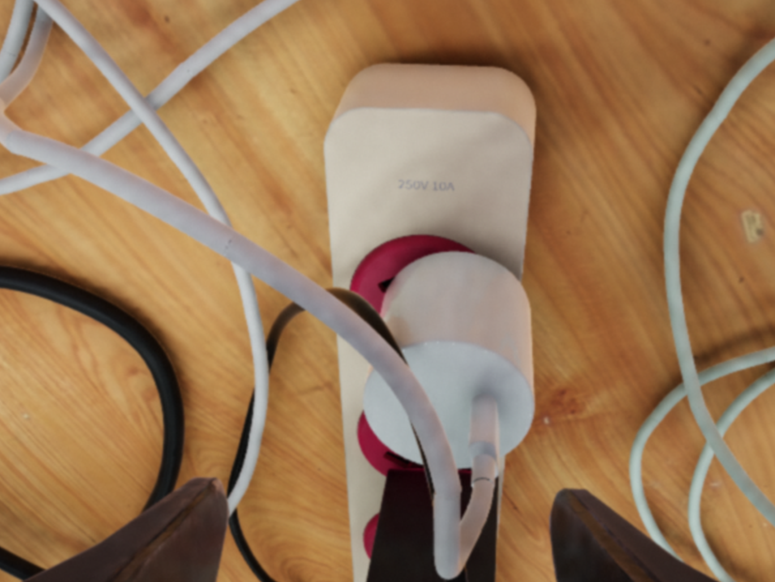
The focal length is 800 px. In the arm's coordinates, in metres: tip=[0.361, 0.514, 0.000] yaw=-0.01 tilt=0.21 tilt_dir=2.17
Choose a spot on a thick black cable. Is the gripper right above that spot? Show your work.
Thick black cable: pixel (11, 277)
Going straight down, the gripper lands at: (408, 387)
Error right in the image ≈ -0.125 m
Error up in the image ≈ -0.024 m, after correcting for the viewing angle (in raw pixels, the point is above the landing spot)
Image right, in the arm's axes = (cos(yaw), sin(yaw)) = (cos(-0.01), sin(-0.01)) = (1.000, -0.010)
Image up, in the arm's axes = (-sin(yaw), cos(yaw)) = (0.010, 1.000)
Move = error right × image right + error up × image up = -0.125 × (1.000, -0.010) + (-0.024) × (0.010, 1.000) = (-0.125, -0.023) m
New position = tip + move = (0.361, 0.514) + (-0.125, -0.023) = (0.236, 0.491) m
Length of the move = √((-0.125)² + (-0.023)²) = 0.127 m
Lined up (within 0.02 m)? 0.127 ≥ 0.02, so no
